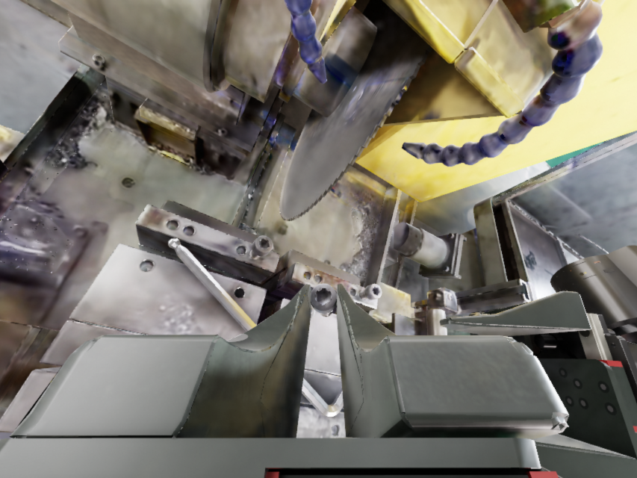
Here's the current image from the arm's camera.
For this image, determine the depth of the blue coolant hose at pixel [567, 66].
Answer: 10.0 centimeters
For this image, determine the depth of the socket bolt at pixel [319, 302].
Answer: 14.8 centimeters
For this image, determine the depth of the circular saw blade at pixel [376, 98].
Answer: 20.2 centimeters
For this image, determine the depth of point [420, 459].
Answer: 2.5 centimeters
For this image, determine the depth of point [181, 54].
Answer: 25.3 centimeters
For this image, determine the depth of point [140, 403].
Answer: 3.1 centimeters
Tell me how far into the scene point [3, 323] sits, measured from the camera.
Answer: 43.7 centimeters
